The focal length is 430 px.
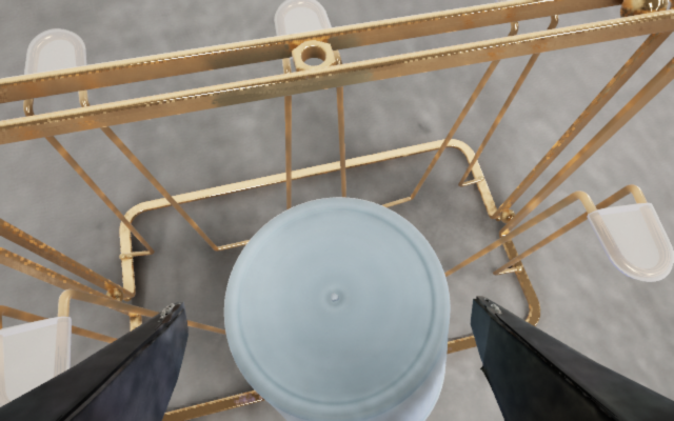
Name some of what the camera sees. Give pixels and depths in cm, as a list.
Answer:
- gold wire cup holder (59, 71): 9.9 cm
- blue cup (340, 320): 10.6 cm

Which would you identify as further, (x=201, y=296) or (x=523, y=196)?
(x=523, y=196)

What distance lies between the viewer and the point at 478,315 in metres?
0.121

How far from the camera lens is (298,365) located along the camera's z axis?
0.103 meters

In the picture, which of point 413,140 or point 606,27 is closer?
point 606,27

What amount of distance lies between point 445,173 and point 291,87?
20.3 cm

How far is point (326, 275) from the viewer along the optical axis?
0.111m

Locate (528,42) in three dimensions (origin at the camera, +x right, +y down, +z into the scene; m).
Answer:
(0.047, -0.042, 0.106)

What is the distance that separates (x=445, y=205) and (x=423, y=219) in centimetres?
1.8

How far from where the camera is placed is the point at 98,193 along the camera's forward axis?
18.7 centimetres

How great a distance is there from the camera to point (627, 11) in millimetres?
114

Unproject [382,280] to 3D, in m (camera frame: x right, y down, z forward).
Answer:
(0.012, 0.018, 0.110)

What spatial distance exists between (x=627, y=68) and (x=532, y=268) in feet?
0.470

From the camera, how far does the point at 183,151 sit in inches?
11.46

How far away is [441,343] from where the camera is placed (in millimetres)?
102

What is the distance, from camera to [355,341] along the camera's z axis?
10.4 centimetres

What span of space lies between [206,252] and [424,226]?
137 mm
